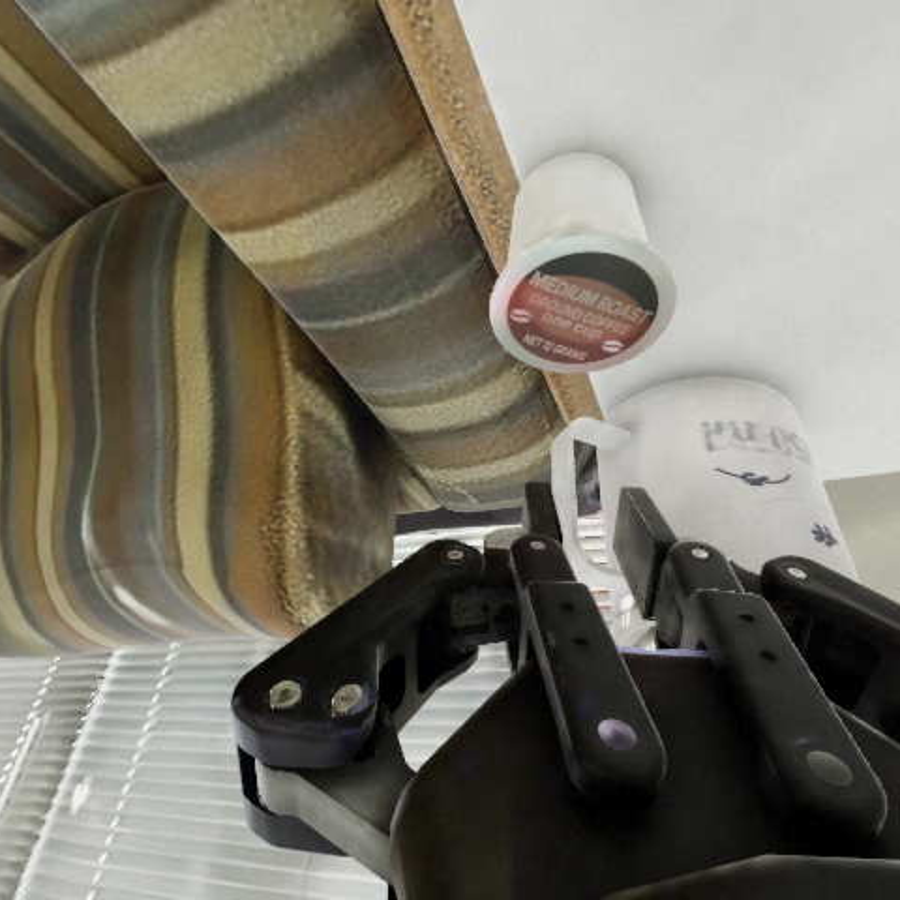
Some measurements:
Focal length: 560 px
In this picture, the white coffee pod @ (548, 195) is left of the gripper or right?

Left.

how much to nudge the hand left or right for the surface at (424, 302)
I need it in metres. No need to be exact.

0.06 m left.

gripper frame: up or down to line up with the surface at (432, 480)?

Down.

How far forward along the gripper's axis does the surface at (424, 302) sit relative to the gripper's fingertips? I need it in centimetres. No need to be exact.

~13 cm.

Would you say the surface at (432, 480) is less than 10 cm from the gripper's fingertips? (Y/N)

N.

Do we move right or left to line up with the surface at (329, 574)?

Left.

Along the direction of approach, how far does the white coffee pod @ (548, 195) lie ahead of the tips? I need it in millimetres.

~13 mm.

